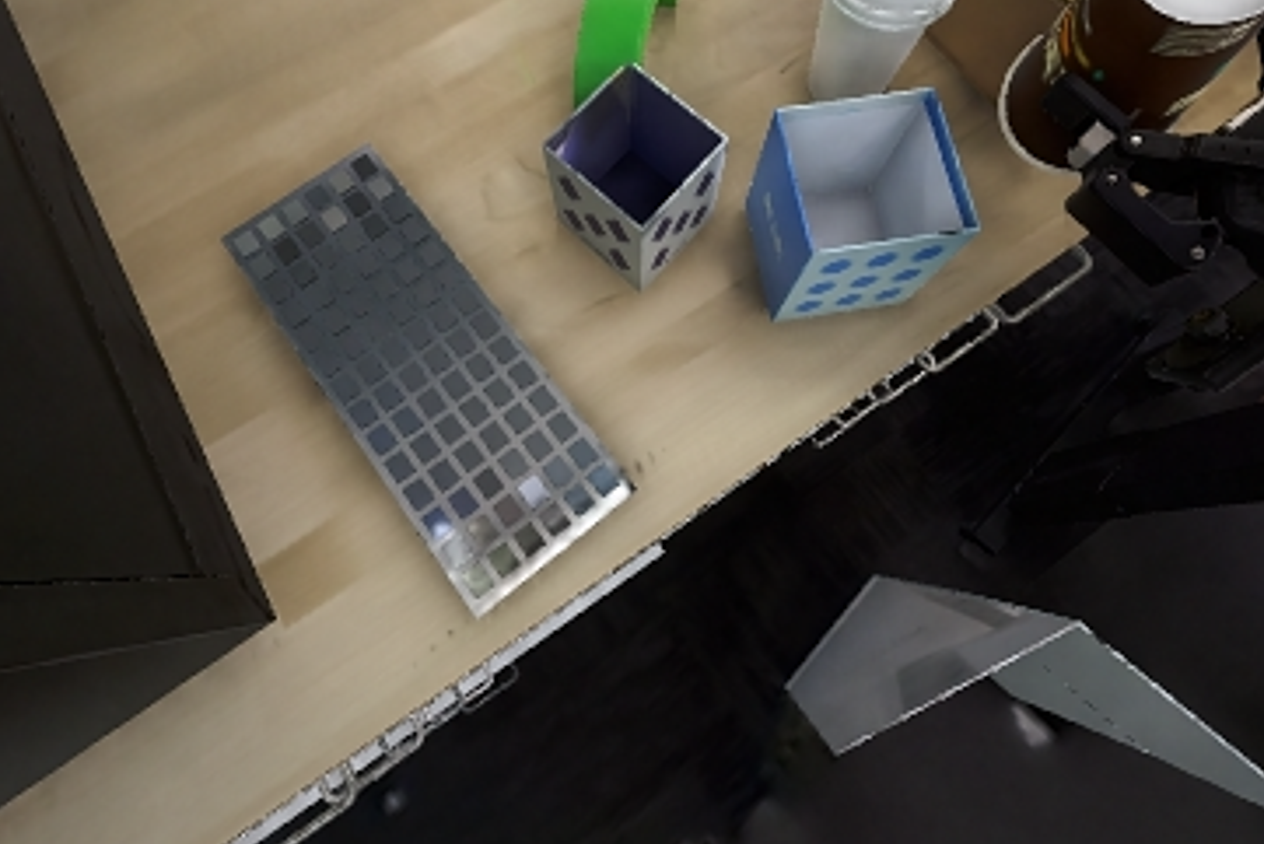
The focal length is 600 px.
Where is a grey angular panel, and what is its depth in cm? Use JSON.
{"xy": [891, 670], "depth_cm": 89.7}
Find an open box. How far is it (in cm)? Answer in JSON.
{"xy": [628, 173], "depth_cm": 42.6}
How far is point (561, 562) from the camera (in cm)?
36.5
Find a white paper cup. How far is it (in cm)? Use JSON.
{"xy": [870, 54], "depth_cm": 38.1}
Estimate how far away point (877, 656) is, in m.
0.96
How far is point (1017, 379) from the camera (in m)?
1.30
